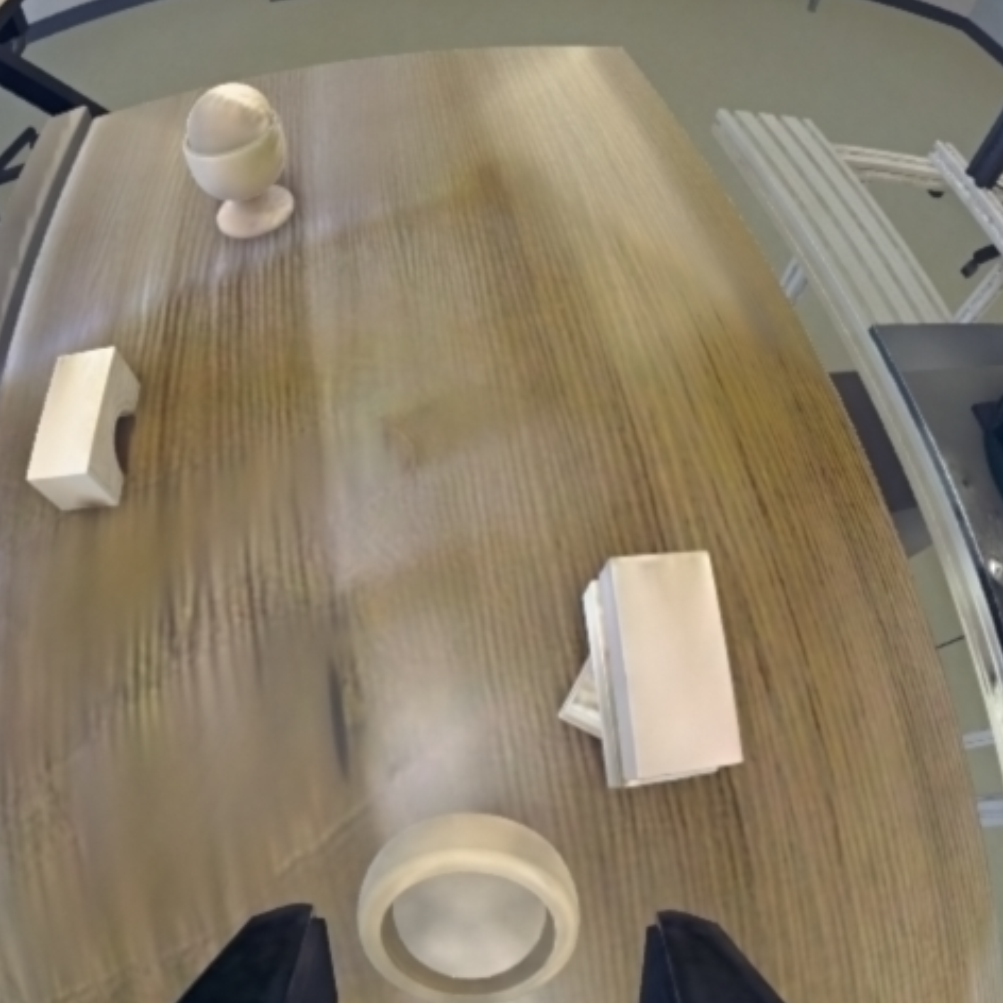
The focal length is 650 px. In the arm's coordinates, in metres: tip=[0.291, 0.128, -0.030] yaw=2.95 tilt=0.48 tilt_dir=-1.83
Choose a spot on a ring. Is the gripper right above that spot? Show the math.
Ring: at (377, 897)
Going straight down, the gripper lands at: (480, 953)
Gap right in the picture ≈ -0.019 m
Gap up in the picture ≈ 0.012 m
Picture right, in the arm's axes = (cos(yaw), sin(yaw)) = (cos(2.95), sin(2.95)) = (-0.982, 0.190)
Picture up, in the arm's axes = (-sin(yaw), cos(yaw)) = (-0.190, -0.982)
Move = gap right × picture right + gap up × picture up = -0.019 × (-0.982, 0.190) + 0.012 × (-0.190, -0.982) = (0.016, -0.015) m
Target = tip + move = (0.291, 0.128) + (0.016, -0.015) = (0.307, 0.113) m
Distance to move = √(0.016² + (-0.015)²) = 0.022 m
Lined up (within 0.02 m)? 0.022 ≥ 0.02, so no
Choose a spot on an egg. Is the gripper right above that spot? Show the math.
Egg: at (211, 130)
Going straight down, the gripper lands at: (480, 953)
Gap right in the picture ≈ -0.122 m
Gap up in the picture ≈ 0.284 m
Picture right, in the arm's axes = (cos(yaw), sin(yaw)) = (cos(2.95), sin(2.95)) = (-0.982, 0.190)
Picture up, in the arm's axes = (-sin(yaw), cos(yaw)) = (-0.190, -0.982)
Move = gap right × picture right + gap up × picture up = -0.122 × (-0.982, 0.190) + 0.284 × (-0.190, -0.982) = (0.066, -0.302) m
Target = tip + move = (0.291, 0.128) + (0.066, -0.302) = (0.357, -0.174) m
Distance to move = √(0.066² + (-0.302)²) = 0.309 m
Lined up (within 0.02 m)? 0.309 ≥ 0.02, so no
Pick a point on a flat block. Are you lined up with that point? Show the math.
Flat block: at (687, 647)
Going straight down, the gripper lands at: (480, 953)
Gap right in the picture ≈ 0.054 m
Gap up in the picture ≈ 0.068 m
Picture right, in the arm's axes = (cos(yaw), sin(yaw)) = (cos(2.95), sin(2.95)) = (-0.982, 0.190)
Picture up, in the arm's axes = (-sin(yaw), cos(yaw)) = (-0.190, -0.982)
Move = gap right × picture right + gap up × picture up = 0.054 × (-0.982, 0.190) + 0.068 × (-0.190, -0.982) = (-0.066, -0.057) m
Target = tip + move = (0.291, 0.128) + (-0.066, -0.057) = (0.225, 0.071) m
Distance to move = √((-0.066)² + (-0.057)²) = 0.087 m
Lined up (within 0.02 m)? 0.087 ≥ 0.02, so no
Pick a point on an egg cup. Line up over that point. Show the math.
Egg cup: at (256, 209)
Going straight down, the gripper lands at: (480, 953)
Gap right in the picture ≈ -0.115 m
Gap up in the picture ≈ 0.293 m
Picture right, in the arm's axes = (cos(yaw), sin(yaw)) = (cos(2.95), sin(2.95)) = (-0.982, 0.190)
Picture up, in the arm's axes = (-sin(yaw), cos(yaw)) = (-0.190, -0.982)
Move = gap right × picture right + gap up × picture up = -0.115 × (-0.982, 0.190) + 0.293 × (-0.190, -0.982) = (0.057, -0.310) m
Target = tip + move = (0.291, 0.128) + (0.057, -0.310) = (0.348, -0.182) m
Distance to move = √(0.057² + (-0.310)²) = 0.315 m
Lined up before moving (within 0.02 m)? 0.315 ≥ 0.02, so no
